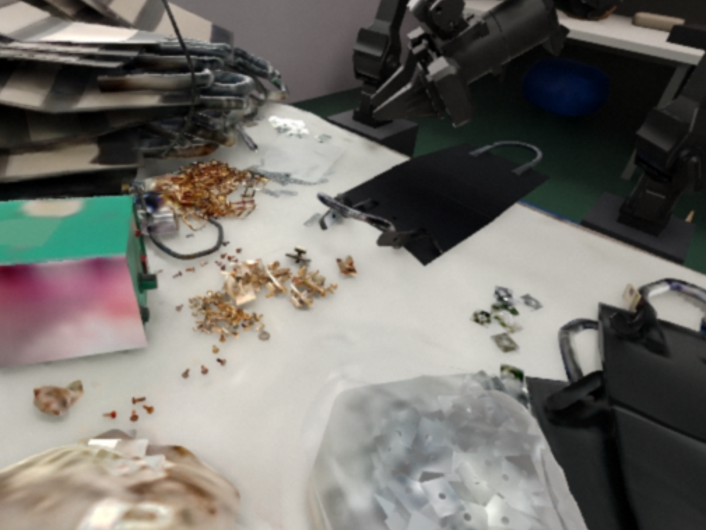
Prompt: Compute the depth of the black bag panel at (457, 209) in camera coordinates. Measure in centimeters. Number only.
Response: 64.0

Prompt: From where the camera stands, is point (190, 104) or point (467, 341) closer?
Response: point (467, 341)

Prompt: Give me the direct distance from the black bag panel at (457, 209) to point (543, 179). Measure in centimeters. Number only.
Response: 22.2

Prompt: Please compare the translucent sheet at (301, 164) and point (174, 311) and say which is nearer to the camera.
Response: point (174, 311)

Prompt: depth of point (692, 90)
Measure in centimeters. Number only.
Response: 55.9

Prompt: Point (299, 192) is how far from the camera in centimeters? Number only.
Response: 63.4

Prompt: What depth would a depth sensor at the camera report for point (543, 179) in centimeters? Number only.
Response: 75.9

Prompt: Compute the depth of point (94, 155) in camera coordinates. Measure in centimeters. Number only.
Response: 52.4

